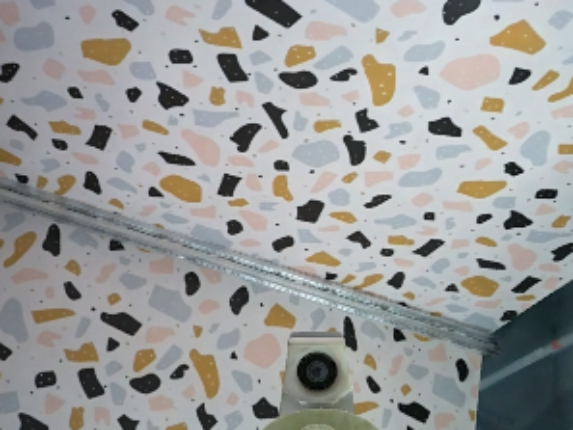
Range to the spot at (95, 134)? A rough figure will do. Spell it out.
Ninety-one centimetres
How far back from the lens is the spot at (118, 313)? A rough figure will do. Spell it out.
One hundred two centimetres
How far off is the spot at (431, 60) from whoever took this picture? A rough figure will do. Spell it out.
Seventy-four centimetres
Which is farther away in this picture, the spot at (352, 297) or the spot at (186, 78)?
The spot at (352, 297)
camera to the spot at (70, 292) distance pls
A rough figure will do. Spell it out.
One hundred one centimetres
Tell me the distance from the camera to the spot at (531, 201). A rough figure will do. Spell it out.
Ninety-one centimetres
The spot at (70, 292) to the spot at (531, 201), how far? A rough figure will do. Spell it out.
Sixty-seven centimetres
